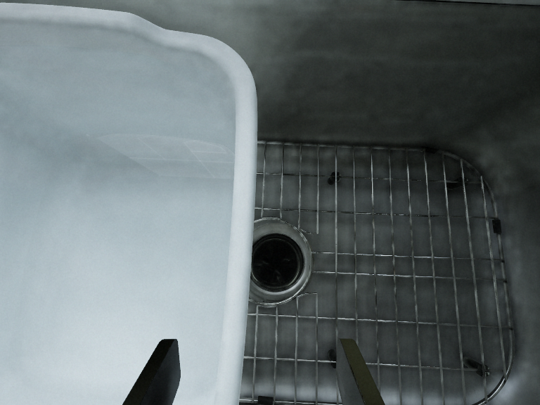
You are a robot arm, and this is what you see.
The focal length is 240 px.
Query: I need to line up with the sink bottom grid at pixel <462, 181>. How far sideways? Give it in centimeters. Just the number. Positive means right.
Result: +29
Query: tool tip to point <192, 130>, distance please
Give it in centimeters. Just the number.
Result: 27
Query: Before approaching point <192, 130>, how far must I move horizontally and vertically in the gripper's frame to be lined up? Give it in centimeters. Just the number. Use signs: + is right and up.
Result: (-10, +12)
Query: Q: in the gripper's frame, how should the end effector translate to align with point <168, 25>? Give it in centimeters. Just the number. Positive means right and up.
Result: (-8, +19)
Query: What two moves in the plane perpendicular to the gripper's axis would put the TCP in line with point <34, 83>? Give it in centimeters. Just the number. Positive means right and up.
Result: (-23, +16)
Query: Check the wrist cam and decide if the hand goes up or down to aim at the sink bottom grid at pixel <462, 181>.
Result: up
